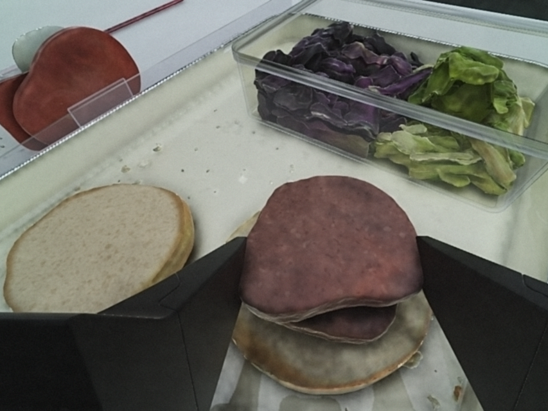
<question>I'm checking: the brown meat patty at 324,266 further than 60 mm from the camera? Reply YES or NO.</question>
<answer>YES.</answer>
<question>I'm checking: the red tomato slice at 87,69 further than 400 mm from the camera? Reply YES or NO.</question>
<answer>NO.</answer>
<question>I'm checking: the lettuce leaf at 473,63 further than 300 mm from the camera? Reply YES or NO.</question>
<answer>NO.</answer>
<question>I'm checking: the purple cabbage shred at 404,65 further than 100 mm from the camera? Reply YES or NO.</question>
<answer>YES.</answer>
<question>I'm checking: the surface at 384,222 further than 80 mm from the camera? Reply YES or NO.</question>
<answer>YES.</answer>
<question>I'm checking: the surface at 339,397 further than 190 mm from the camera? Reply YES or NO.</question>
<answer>NO.</answer>
